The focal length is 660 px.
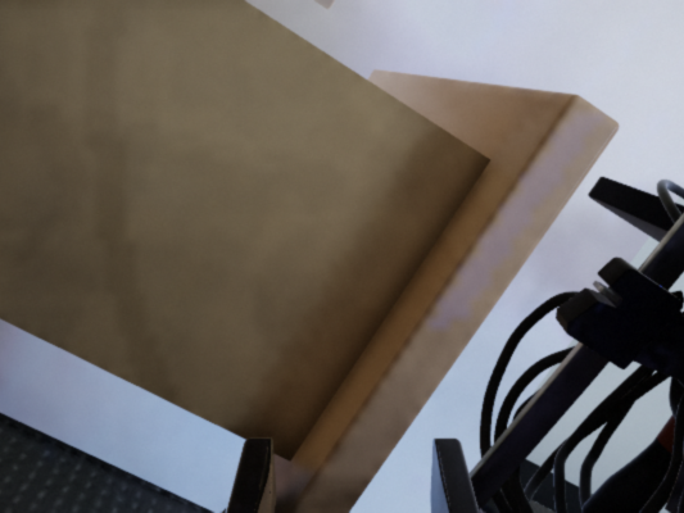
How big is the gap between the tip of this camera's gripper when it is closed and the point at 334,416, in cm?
1.6

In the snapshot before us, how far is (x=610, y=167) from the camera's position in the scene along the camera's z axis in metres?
0.939

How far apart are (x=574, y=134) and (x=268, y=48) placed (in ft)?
0.228

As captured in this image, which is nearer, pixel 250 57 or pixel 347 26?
pixel 250 57

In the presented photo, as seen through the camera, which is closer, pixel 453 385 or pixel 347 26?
pixel 347 26

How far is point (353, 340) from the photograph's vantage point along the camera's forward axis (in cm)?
17.0

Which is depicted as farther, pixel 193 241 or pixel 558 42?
pixel 558 42

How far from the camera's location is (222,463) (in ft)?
3.408

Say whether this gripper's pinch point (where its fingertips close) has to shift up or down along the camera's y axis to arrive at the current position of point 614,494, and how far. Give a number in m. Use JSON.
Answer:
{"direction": "down", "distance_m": 0.073}

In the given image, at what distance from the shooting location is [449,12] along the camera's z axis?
869mm

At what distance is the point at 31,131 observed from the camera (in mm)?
151

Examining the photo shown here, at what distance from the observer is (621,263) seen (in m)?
0.319

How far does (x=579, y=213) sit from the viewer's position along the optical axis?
0.956 metres

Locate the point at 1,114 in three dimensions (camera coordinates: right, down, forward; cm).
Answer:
(-7.7, -3.2, 14.9)

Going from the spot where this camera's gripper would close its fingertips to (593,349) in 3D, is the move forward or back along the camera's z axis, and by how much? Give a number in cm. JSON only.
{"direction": "forward", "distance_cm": 15.1}

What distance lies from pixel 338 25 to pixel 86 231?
77.1 cm

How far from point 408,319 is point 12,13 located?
11.1 centimetres

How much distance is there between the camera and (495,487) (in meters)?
0.357

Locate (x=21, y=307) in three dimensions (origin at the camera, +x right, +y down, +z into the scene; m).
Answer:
(-0.079, 0.012, 0.163)

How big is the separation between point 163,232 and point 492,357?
0.911 meters

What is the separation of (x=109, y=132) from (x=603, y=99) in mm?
888

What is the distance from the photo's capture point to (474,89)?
0.207 meters

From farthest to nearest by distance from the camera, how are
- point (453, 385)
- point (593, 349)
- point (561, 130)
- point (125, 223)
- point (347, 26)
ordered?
1. point (453, 385)
2. point (347, 26)
3. point (593, 349)
4. point (125, 223)
5. point (561, 130)

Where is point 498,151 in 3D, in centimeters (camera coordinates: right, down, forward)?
(3.8, -2.5, 15.7)

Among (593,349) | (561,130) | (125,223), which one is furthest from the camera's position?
(593,349)

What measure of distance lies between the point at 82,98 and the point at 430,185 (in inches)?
3.27

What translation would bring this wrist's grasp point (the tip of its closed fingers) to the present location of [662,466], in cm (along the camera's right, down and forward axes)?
(16.2, 5.4, 16.4)
